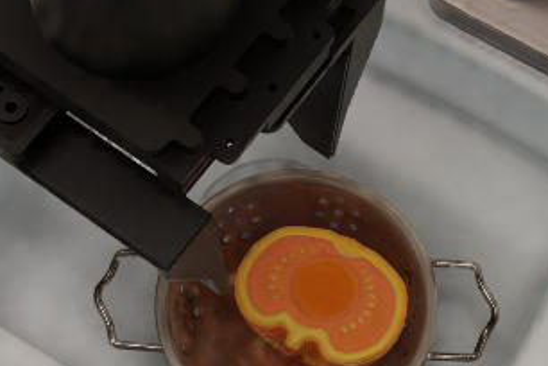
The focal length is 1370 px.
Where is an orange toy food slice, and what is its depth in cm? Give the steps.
Position in the image: (307, 311)
Endpoints: (243, 258), (399, 336)
Apparent size = √((399 - 243)² + (336 - 258)²) = 174 px
Real size ≈ 6.3 cm
Distance = focal length × real size / apparent size = 1370 × 6.3 / 174 = 49.6 cm
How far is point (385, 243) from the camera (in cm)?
51.2
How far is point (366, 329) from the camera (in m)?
0.49
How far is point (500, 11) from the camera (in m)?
0.50
